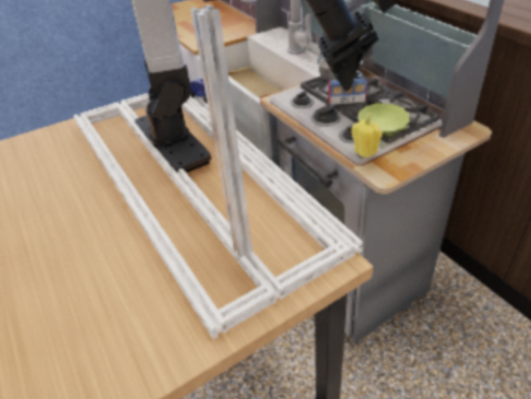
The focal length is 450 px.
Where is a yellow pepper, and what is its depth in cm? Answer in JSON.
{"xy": [369, 136], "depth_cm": 73.9}
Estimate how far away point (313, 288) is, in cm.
58.8
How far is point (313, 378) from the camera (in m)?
1.04
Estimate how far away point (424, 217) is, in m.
0.98
